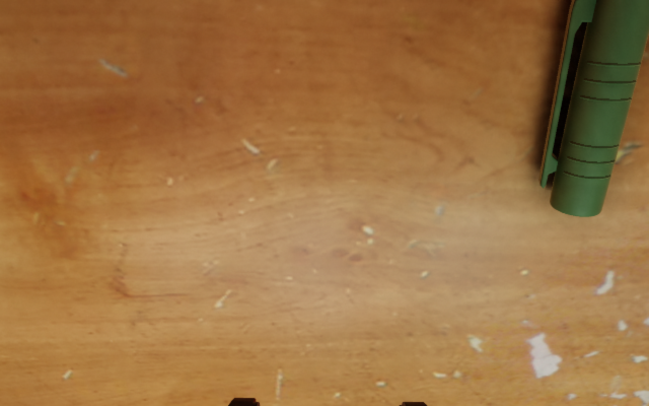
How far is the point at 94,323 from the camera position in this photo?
159 millimetres

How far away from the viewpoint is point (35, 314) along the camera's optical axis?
157 millimetres

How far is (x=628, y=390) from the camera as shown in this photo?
0.170 m

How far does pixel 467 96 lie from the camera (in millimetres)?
125

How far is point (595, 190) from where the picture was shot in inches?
4.76

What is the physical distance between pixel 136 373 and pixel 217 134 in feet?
0.311

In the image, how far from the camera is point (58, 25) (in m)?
0.118

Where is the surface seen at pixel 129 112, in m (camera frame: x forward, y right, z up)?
(0.127, -0.052, 0.024)

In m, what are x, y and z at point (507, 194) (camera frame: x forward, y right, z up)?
(0.137, 0.052, 0.002)

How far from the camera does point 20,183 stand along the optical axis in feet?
0.448

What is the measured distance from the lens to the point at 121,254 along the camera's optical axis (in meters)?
0.147

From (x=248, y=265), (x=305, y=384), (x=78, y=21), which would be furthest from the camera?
(x=305, y=384)

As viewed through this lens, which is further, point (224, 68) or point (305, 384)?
point (305, 384)

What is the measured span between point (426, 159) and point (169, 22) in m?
0.075

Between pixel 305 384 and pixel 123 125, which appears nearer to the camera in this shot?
pixel 123 125

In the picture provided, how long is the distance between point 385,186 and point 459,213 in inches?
0.93
